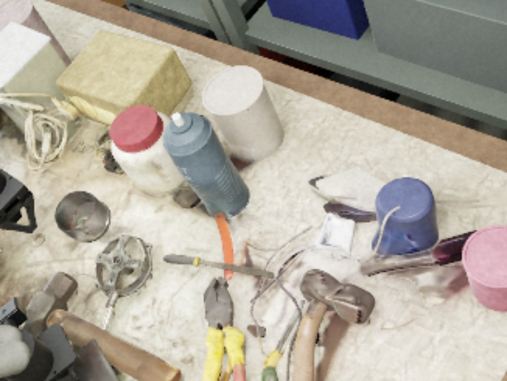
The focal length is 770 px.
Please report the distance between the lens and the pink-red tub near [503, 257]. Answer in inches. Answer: 34.8
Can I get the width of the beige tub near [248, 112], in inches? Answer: 3.4
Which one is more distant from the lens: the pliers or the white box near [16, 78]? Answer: white box
